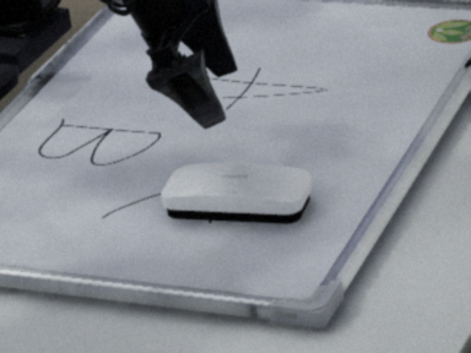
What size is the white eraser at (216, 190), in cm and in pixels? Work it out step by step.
Real size: about 13.1 cm
Endpoints: (163, 188), (308, 195)
Apparent size = sqrt((308 - 163)^2 + (195 - 188)^2) = 145 px
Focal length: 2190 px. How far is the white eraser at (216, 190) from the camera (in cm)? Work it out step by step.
Depth = focal length * real size / apparent size = 2190 * 13.1 / 145 = 197.9 cm
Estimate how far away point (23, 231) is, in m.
1.963
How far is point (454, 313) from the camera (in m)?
1.780
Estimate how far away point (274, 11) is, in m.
2.301
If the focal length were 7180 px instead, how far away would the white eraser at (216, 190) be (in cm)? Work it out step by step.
Depth = focal length * real size / apparent size = 7180 * 13.1 / 145 = 648.7 cm
